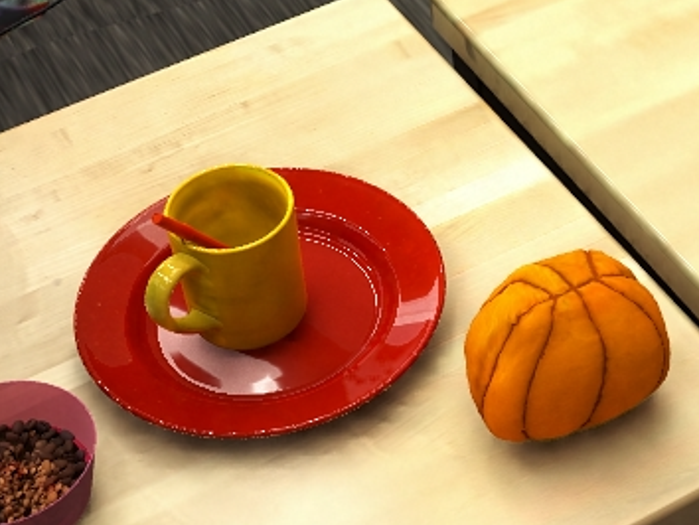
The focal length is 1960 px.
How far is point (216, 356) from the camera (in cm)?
135.7
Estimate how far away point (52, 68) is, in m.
3.103
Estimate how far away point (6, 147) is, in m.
1.537
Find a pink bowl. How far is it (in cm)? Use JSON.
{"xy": [50, 520], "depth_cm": 122.3}
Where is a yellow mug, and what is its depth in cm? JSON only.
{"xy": [251, 275], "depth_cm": 130.6}
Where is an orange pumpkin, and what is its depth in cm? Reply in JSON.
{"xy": [530, 330], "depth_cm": 122.2}
